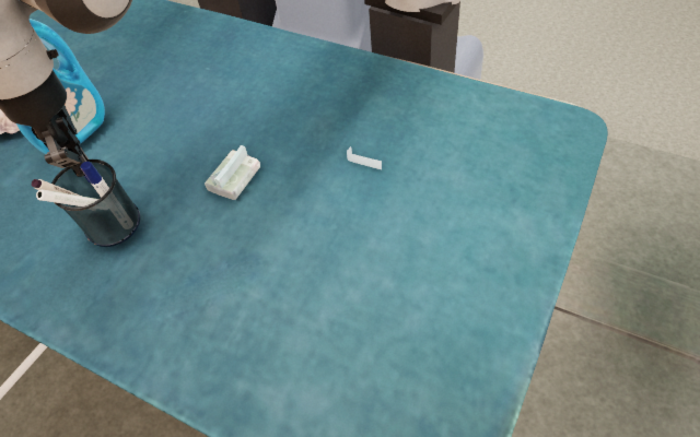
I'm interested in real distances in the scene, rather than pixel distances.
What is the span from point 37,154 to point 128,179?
0.627 ft

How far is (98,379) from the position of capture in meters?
1.47

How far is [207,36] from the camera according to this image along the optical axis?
43.75 inches

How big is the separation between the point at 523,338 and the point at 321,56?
0.64m

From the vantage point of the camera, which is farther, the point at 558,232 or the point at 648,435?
the point at 648,435

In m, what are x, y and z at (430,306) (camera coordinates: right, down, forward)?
(0.105, 0.116, 0.728)

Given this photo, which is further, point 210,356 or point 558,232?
point 558,232

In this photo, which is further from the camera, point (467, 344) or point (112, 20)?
point (467, 344)

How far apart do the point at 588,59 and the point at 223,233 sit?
5.630 ft

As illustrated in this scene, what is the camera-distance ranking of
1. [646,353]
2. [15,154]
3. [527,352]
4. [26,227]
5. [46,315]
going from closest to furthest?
[527,352], [46,315], [26,227], [15,154], [646,353]

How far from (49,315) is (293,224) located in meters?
0.36

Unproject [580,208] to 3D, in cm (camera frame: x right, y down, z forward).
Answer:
(33.1, -1.5, 79.7)

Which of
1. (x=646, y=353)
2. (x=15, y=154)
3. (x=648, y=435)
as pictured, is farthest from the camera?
(x=646, y=353)

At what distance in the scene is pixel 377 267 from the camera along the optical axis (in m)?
0.77

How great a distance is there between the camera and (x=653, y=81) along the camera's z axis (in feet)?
6.36

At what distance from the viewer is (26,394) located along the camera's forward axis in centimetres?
146.7

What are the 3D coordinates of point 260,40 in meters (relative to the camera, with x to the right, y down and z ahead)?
(-0.175, -0.349, 1.088)

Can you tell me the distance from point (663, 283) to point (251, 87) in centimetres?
120.6

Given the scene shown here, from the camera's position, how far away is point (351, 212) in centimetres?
82.8

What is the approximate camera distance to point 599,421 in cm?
130.6

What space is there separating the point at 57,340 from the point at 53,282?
3.81 inches

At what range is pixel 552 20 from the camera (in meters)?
2.18

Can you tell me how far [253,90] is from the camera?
3.300ft
